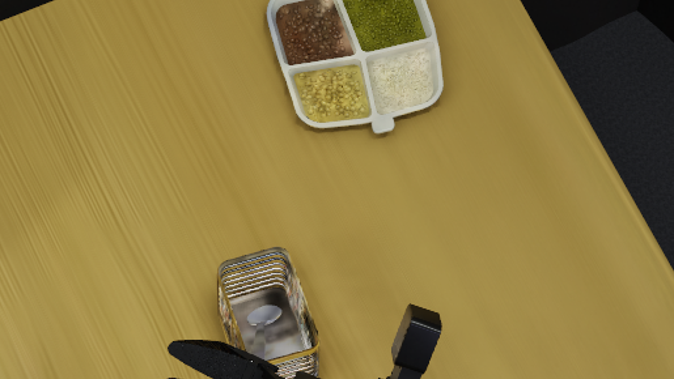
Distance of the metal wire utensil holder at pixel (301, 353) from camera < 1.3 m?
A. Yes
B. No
B. No
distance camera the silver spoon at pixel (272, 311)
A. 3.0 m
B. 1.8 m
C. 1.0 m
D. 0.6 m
A. 3.0 m
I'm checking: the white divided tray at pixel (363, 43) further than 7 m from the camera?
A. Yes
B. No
B. No
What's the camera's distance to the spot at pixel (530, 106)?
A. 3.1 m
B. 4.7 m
A. 3.1 m
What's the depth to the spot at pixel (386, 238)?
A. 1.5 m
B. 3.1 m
B. 3.1 m
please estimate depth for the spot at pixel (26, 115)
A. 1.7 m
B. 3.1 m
B. 3.1 m
